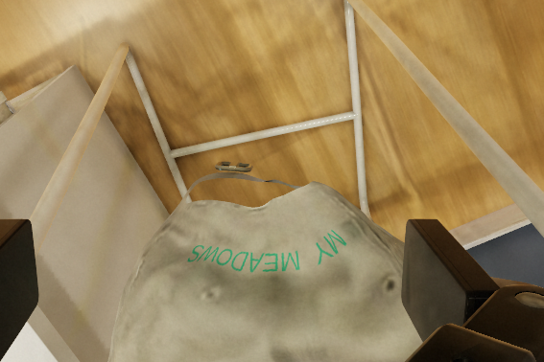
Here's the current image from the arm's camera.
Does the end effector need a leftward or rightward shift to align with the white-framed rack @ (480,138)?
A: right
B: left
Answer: A
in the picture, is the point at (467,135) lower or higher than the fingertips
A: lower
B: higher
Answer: B
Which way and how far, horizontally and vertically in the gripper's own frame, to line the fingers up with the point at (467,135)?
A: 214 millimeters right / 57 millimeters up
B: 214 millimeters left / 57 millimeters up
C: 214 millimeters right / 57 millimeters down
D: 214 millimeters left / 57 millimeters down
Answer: C
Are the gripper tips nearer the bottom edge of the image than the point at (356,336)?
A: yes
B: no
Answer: B
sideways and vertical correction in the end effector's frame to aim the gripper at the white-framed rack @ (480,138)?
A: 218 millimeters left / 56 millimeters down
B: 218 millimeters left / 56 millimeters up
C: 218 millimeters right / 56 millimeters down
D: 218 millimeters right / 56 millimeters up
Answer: C
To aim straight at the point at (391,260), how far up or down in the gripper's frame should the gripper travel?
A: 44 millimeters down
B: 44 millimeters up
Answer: A
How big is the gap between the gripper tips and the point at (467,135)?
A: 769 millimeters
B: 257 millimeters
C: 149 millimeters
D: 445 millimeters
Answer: D
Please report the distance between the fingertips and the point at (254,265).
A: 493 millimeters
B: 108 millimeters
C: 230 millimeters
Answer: B
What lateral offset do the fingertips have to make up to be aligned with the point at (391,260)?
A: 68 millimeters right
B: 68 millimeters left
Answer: A
